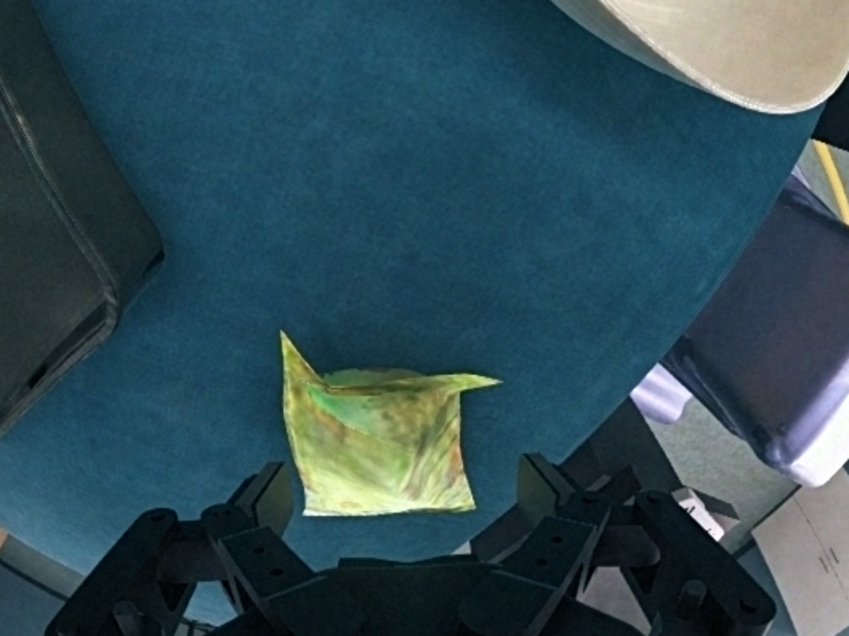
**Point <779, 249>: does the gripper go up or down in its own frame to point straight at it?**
up

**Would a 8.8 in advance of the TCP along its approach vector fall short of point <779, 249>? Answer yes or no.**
No.

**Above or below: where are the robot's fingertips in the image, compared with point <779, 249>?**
Below.

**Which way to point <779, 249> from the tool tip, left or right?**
right

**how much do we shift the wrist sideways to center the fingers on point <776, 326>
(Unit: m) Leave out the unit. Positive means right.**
0.301

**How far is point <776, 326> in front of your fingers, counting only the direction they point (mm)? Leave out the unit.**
79

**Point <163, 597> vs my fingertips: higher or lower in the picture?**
Lower.

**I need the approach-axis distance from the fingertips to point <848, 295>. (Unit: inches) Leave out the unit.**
0.7

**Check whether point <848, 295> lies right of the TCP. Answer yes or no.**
Yes.

